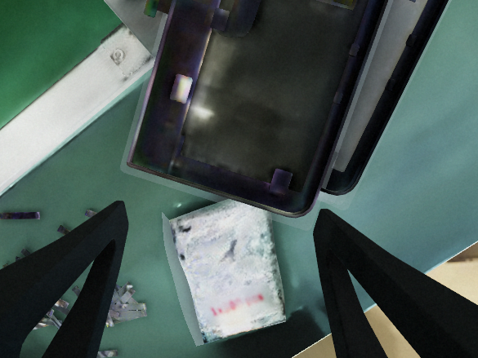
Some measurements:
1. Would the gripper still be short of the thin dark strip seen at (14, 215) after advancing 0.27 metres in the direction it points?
no
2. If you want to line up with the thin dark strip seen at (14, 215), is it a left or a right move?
left
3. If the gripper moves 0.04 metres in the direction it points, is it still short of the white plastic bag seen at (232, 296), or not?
yes
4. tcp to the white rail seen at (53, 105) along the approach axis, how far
about 0.185 metres
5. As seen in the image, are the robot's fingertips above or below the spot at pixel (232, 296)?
above
